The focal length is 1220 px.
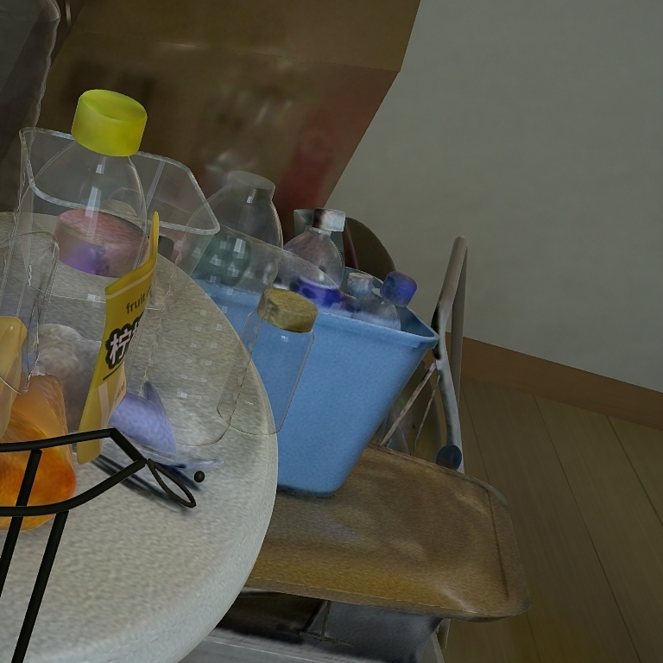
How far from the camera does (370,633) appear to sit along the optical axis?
115.7 centimetres

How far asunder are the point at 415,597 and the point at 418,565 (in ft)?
0.25

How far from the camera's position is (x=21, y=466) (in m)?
0.56

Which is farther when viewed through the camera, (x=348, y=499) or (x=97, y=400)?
(x=348, y=499)

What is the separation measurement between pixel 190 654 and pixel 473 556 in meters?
0.29

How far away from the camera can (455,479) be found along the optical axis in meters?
1.41

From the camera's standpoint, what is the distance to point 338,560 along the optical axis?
1.11 m

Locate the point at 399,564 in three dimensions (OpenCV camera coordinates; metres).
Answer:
(0.063, 0.216, 1.135)

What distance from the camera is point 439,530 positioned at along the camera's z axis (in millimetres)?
1244

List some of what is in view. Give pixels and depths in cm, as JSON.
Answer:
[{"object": "black wire rack", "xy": [14, 532], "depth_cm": 41.9}]

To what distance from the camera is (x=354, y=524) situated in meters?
1.20

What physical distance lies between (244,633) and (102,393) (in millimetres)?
643

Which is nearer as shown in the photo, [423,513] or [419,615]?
[419,615]

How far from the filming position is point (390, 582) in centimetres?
109.4

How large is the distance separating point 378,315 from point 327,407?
104 millimetres

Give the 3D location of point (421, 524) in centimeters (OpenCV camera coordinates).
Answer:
(9.2, 19.7, 124.6)

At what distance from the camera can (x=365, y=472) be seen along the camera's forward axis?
4.422ft

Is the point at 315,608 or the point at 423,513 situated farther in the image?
the point at 423,513
